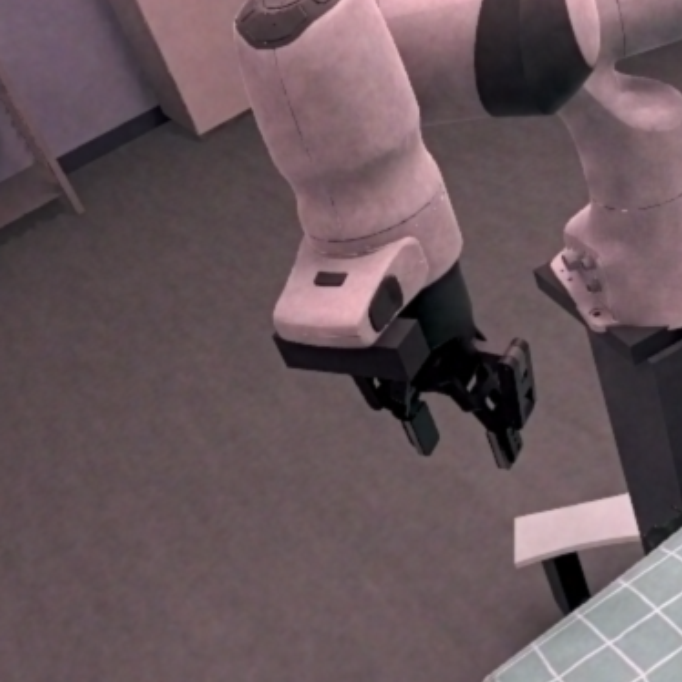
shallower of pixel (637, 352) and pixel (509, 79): pixel (509, 79)
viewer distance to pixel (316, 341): 56.3 cm
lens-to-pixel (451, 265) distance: 58.9 cm
